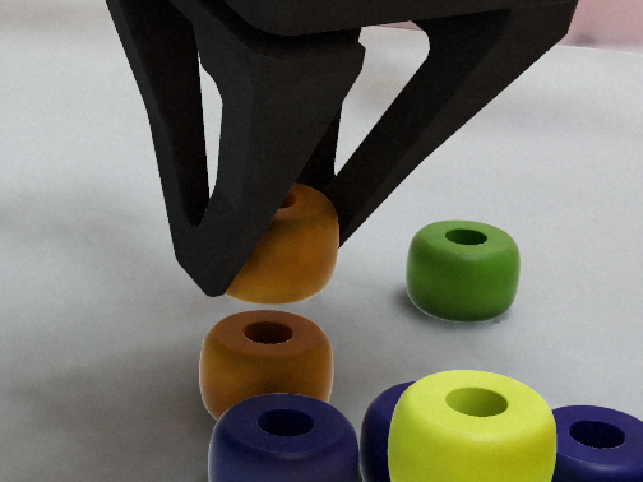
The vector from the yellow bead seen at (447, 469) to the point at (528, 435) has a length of 1.5 centimetres.
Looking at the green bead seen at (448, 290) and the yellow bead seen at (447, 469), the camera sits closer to the yellow bead.
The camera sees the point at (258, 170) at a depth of 25.6 centimetres.
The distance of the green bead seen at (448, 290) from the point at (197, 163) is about 9.3 centimetres.
